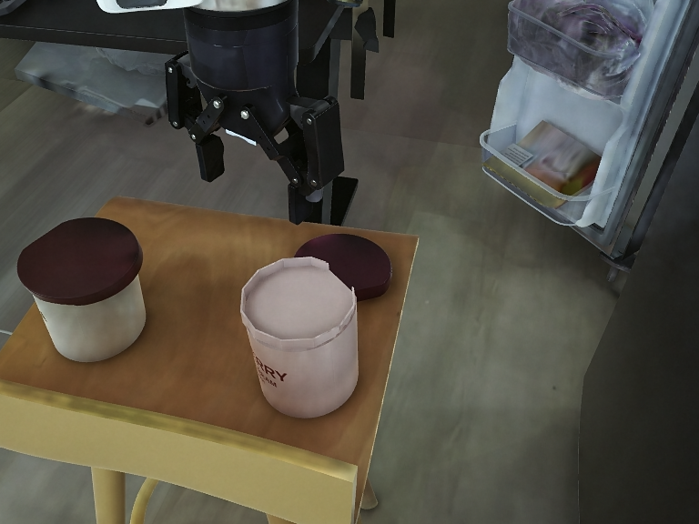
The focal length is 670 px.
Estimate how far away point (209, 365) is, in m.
0.598
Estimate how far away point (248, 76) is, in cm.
42.7
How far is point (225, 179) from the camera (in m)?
1.809
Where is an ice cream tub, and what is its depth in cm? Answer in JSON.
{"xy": [88, 325], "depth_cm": 56.1}
